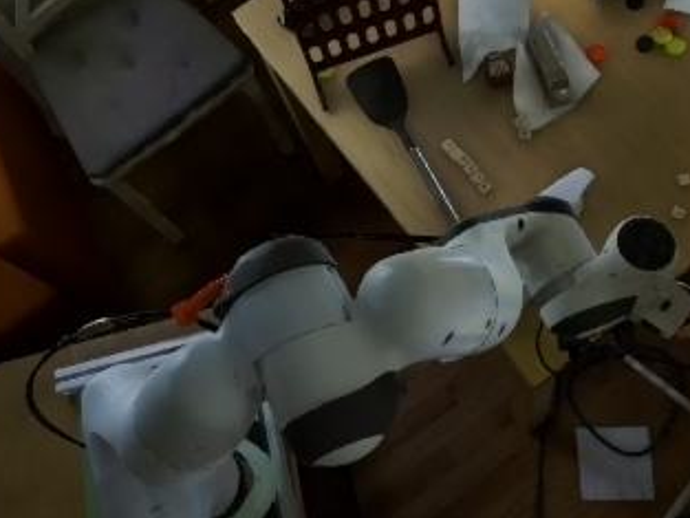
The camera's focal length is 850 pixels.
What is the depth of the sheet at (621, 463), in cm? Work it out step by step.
Physical size: about 16.2 cm
Endpoints: (580, 463), (651, 463)
Apparent size = 651 - 580 = 71 px
Depth = focal length * physical size / apparent size = 850 * 16.2 / 71 = 193.9 cm
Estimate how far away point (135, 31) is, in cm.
193.5
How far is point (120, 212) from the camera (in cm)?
235.5
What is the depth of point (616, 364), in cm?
204.0
